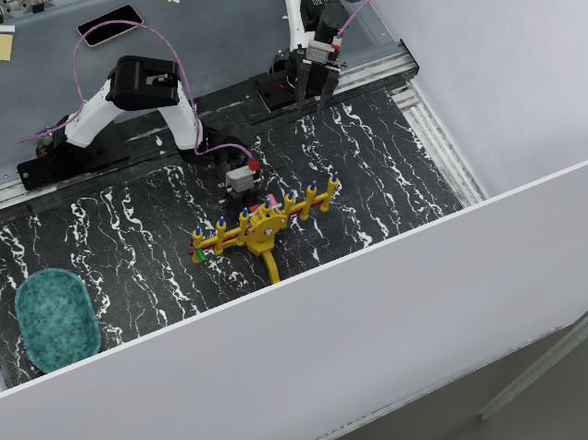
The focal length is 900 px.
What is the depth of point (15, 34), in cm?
223.8
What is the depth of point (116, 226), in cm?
202.2
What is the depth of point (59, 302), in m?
1.919
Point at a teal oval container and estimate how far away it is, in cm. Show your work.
Position in the image: (53, 312)
Edge pixels: (20, 329), (92, 306)
Apparent span = √((92 − 20)² + (329 − 306)²) = 76 px
True span ≈ 15.2 cm
Distance = focal length × true span / apparent span = 900 × 15.2 / 76 = 180.0 cm
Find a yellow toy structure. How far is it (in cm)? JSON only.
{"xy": [290, 197], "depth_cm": 185.2}
